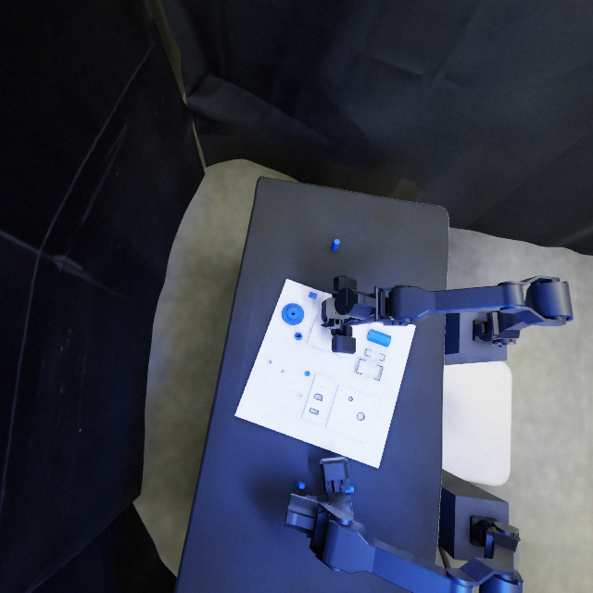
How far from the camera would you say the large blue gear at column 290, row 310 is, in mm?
896
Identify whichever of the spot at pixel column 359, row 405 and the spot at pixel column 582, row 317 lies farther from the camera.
spot at pixel column 582, row 317
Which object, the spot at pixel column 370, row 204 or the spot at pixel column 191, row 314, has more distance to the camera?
spot at pixel column 191, row 314
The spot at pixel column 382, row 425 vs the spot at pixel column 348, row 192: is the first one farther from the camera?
nope
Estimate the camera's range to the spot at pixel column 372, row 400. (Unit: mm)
869
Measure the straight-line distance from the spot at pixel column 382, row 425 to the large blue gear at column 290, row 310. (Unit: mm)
380
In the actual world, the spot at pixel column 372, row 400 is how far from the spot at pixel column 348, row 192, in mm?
611
